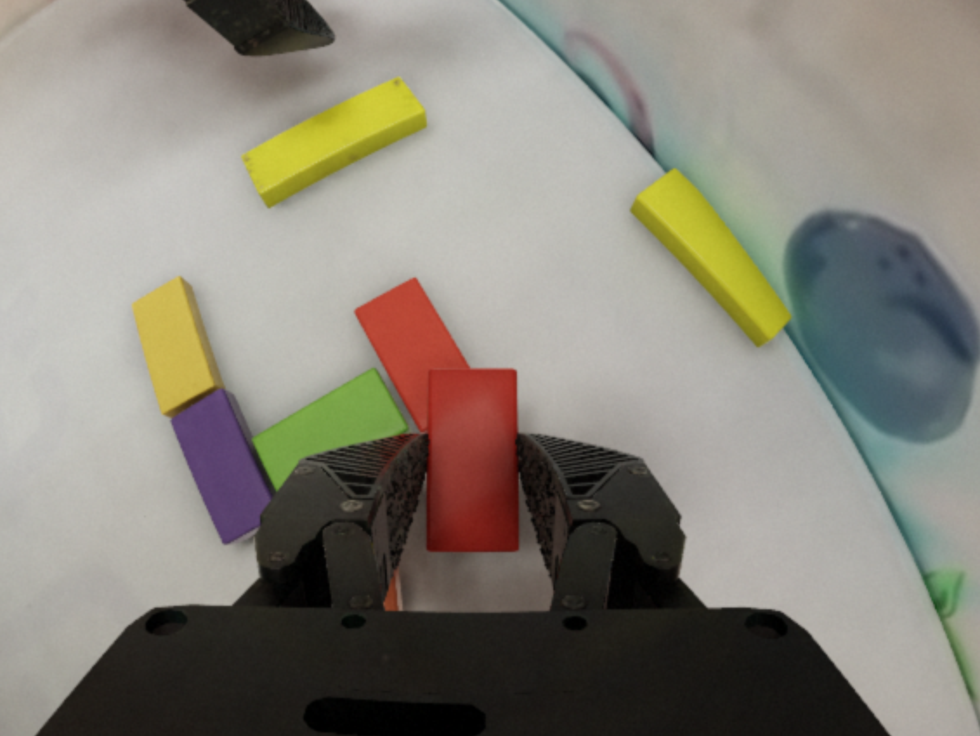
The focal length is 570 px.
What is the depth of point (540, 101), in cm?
27.7
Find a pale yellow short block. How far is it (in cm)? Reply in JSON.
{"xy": [169, 323], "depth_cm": 23.5}
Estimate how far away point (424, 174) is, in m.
0.267
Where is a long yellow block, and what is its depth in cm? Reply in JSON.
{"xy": [314, 150], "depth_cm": 25.3}
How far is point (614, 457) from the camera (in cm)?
15.2
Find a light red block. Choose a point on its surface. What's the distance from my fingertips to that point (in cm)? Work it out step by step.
Where the fingertips would meet: pixel (472, 452), depth ~ 19.3 cm
Light red block: pixel (401, 341), depth ~ 23.3 cm
Ahead = object depth - fingertip depth = 23.3 - 19.3 = 4.0 cm
Right of the fingertips ~ -2.9 cm
Down from the fingertips ~ -4.2 cm
Total distance = sqrt(ahead**2 + right**2 + down**2) = sqrt(4.0**2 + (-2.9)**2 + (-4.2)**2) = 6.5 cm
